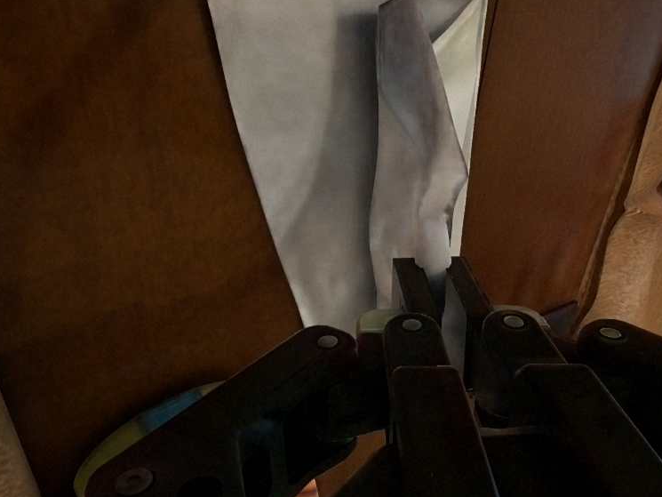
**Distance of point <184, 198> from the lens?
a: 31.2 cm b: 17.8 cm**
b

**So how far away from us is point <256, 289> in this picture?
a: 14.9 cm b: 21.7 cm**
b

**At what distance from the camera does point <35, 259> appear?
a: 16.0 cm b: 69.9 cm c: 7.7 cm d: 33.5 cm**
a

